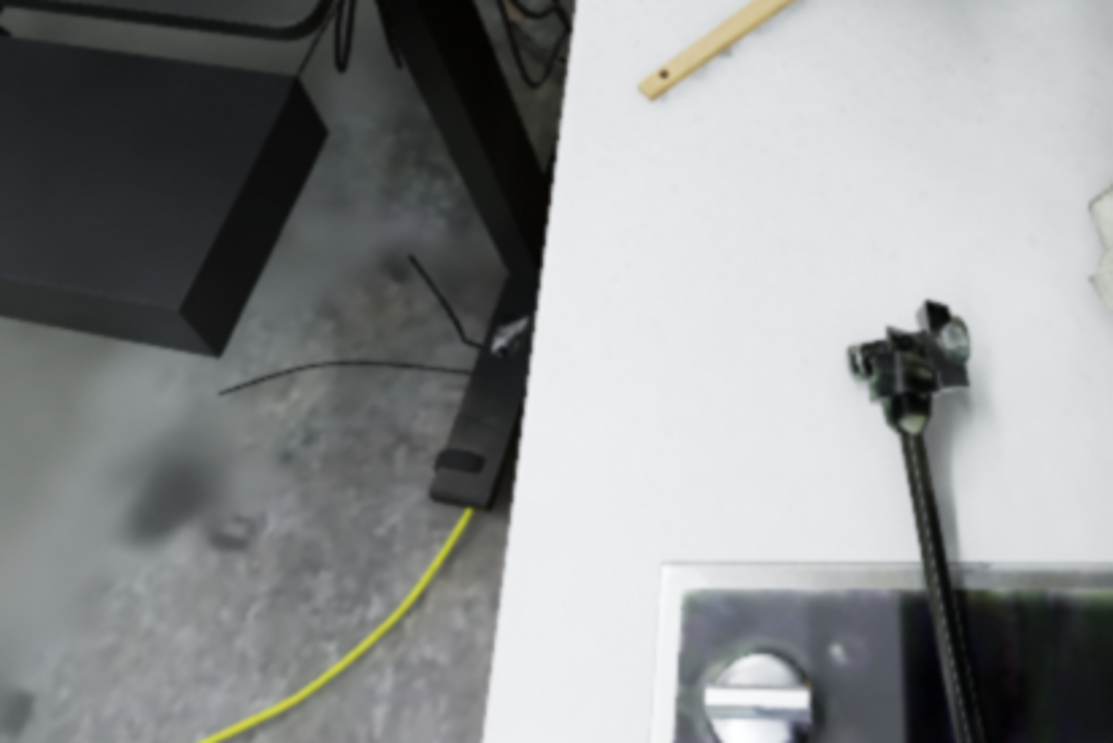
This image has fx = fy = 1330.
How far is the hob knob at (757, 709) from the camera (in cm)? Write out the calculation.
Physical span ≈ 4.2 cm
Edge pixels: (705, 709), (815, 709)
Span in pixels = 815 − 705 = 110 px
Distance from the camera = focal length × physical span / span in pixels = 1330 × 4.2 / 110 = 50.8 cm
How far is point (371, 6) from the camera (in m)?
1.991
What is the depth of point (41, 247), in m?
1.643
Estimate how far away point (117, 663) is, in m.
1.472
